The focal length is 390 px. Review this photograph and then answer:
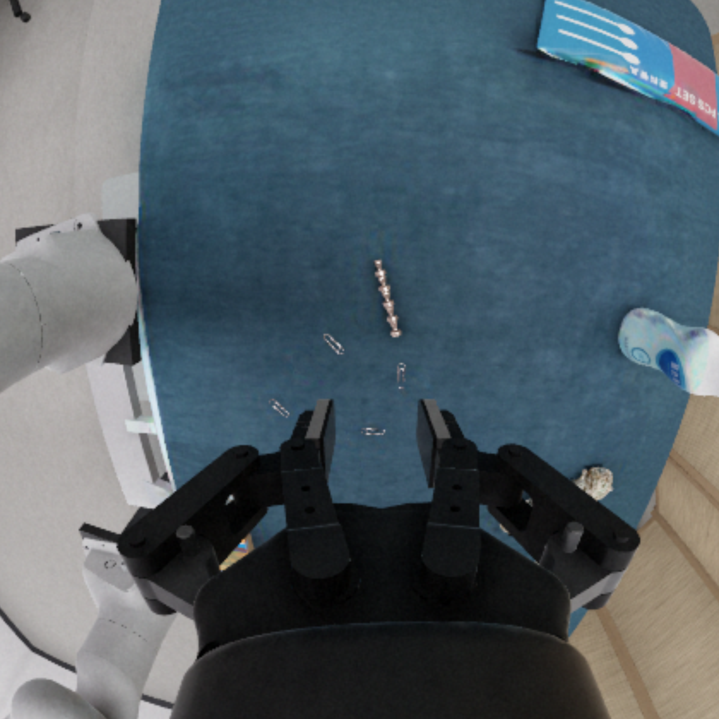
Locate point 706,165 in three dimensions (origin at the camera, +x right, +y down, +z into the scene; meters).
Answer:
(0.451, -0.253, 0.314)

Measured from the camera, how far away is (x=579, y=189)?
344 millimetres

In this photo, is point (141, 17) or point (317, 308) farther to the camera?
point (141, 17)

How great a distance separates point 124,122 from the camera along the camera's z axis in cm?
95.0

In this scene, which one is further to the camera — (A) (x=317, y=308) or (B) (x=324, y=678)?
(A) (x=317, y=308)

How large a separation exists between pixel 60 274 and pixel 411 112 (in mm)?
372

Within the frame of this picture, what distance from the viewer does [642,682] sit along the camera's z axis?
87.6 cm

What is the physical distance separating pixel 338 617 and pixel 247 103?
0.423m

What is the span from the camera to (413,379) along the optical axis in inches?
16.54

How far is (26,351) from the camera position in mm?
236

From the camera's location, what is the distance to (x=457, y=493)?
0.306ft

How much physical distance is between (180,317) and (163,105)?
245 mm

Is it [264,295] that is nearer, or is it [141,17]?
[264,295]

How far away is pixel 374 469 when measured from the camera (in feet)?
1.512

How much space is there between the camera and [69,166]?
0.992 metres

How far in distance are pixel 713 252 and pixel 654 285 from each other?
0.411 ft

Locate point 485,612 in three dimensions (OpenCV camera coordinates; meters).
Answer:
(0.025, 0.051, 0.063)

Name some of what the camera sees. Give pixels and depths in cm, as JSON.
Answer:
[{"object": "white bottle", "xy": [658, 336], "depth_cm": 32.8}]
